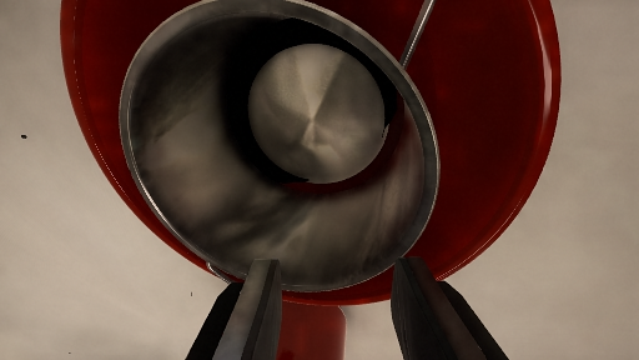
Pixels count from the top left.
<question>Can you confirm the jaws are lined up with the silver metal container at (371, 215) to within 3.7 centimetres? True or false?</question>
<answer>True</answer>
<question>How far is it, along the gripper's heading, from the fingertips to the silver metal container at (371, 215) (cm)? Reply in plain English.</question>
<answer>Close to 4.0 centimetres.</answer>
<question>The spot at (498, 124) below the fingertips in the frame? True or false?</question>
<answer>False.</answer>
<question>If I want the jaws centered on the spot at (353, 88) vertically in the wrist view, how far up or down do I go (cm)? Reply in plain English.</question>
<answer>Roughly 5.5 centimetres up.</answer>
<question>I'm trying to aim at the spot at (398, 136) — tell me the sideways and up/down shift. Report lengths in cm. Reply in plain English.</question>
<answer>Translate 3.3 centimetres to the right and 3.3 centimetres up.</answer>
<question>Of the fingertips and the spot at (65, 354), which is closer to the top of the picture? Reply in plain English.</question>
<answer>The fingertips are nearer the top of the picture than the spot at (65, 354).</answer>
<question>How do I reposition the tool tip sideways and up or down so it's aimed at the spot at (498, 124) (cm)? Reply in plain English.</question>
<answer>5.4 centimetres to the right and 4.3 centimetres up in the gripper's frame.</answer>
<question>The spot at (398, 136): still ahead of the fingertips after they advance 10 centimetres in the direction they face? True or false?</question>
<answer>False</answer>
